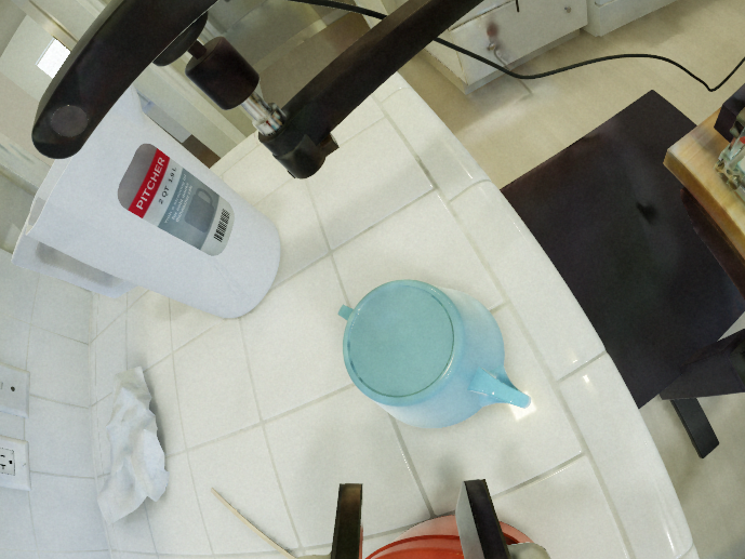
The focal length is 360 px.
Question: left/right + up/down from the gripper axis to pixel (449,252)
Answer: In the end effector's frame, pointing the fingers straight at pixel (449,252) calls for a shift of 4.3 centimeters right and 4.3 centimeters up.

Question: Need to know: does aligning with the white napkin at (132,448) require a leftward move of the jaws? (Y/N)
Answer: Y

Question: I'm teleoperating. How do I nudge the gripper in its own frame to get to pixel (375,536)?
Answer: The gripper should go 1.0 centimeters left, 13.3 centimeters down and 6.6 centimeters forward.

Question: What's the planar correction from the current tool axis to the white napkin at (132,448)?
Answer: Go 26.7 centimeters left and 16.5 centimeters down.

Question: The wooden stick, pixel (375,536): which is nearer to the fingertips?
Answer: It would be pixel (375,536).

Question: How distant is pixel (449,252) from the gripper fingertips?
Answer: Approximately 18.4 centimeters.

